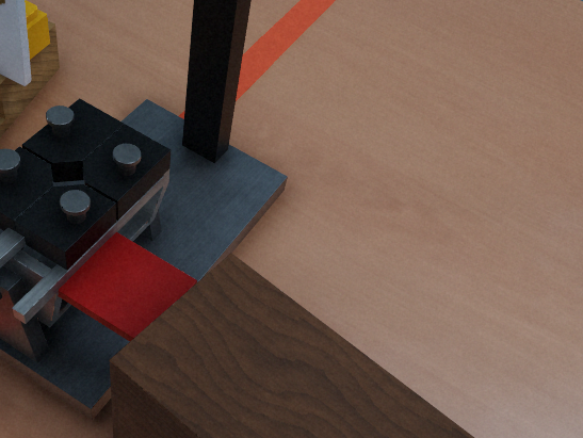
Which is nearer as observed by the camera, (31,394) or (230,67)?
(31,394)

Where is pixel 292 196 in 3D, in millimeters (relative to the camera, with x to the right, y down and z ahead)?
(0, -12, 412)

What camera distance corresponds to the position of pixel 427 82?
50.0 centimetres

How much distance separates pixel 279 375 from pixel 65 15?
1.096 feet

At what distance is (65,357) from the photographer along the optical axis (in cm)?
31.0

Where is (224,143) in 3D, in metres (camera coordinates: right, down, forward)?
(-0.037, -0.041, 0.397)

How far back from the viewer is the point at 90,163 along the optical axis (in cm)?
28.9

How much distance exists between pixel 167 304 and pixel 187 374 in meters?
0.05

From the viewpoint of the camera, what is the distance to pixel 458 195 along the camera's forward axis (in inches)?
17.20

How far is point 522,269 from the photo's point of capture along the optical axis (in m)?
0.41

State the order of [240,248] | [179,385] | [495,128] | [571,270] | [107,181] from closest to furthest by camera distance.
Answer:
[179,385] < [107,181] < [240,248] < [571,270] < [495,128]

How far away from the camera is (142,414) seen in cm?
24.0

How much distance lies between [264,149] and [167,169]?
129 mm

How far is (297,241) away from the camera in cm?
39.2

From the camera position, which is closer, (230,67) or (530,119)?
(230,67)

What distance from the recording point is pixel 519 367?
0.37 metres

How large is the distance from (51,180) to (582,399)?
27.4 cm
